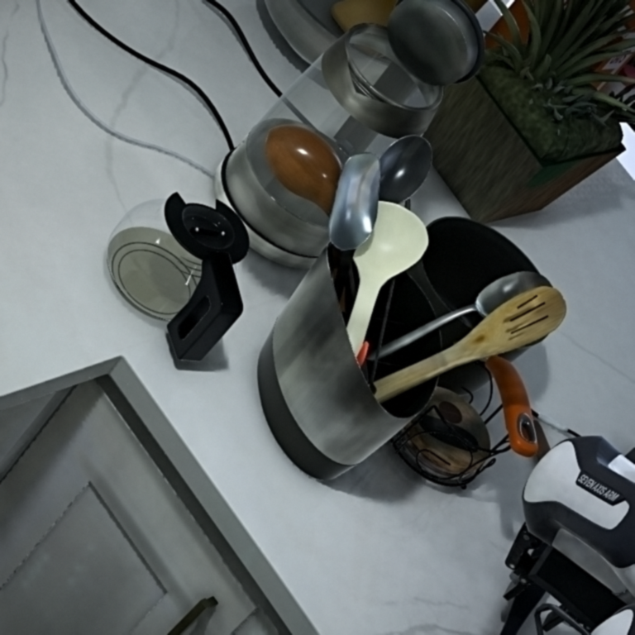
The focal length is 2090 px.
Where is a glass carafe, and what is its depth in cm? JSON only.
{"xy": [143, 258], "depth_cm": 198.8}
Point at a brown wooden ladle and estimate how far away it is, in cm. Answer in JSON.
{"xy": [289, 150], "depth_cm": 196.5}
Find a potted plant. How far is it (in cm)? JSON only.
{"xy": [501, 112], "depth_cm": 234.6}
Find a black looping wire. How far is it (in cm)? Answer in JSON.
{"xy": [508, 447], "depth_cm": 207.6}
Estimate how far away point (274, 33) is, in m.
2.44
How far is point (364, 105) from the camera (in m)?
2.06
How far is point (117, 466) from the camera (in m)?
2.04
